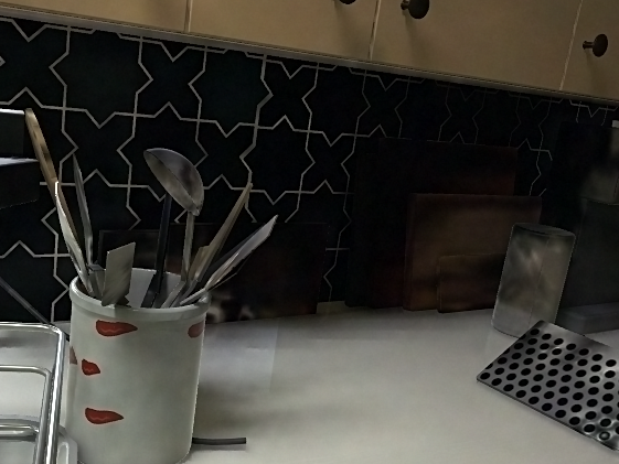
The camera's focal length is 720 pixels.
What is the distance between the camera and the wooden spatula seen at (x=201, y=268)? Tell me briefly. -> 75.3 cm, roughly.
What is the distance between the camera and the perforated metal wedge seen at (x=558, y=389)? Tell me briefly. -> 102.7 cm, roughly.
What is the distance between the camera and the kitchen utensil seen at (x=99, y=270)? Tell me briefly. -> 74.1 cm, roughly.
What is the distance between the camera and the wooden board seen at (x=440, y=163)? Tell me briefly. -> 142.5 cm, roughly.
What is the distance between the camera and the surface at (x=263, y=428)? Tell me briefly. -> 83.1 cm, roughly.
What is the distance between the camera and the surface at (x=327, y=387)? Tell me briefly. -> 97.7 cm, roughly.
